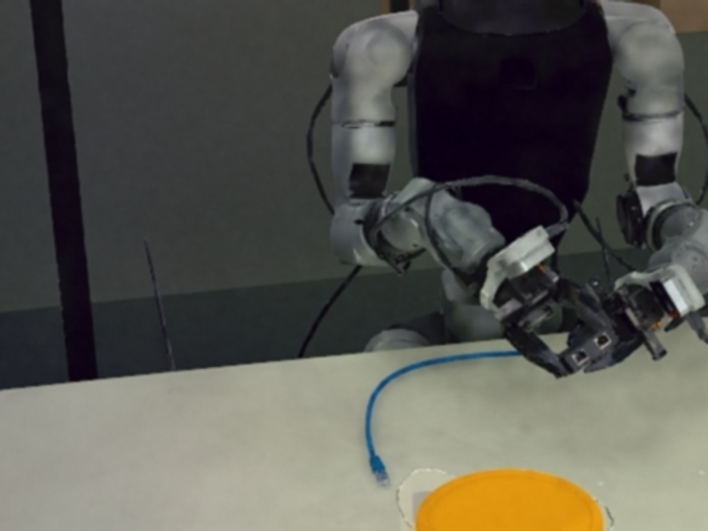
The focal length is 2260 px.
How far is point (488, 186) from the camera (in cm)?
240.0
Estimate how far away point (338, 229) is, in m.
2.309
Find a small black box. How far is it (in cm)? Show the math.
Position in the image: (575, 354)
Opposite edges: (563, 366), (613, 330)
Apparent span = √((613 - 563)² + (366 - 330)²) = 62 px
Physical span ≈ 5.9 cm
Depth = focal length × physical span / apparent span = 2260 × 5.9 / 62 = 215.1 cm
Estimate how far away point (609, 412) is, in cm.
221.4
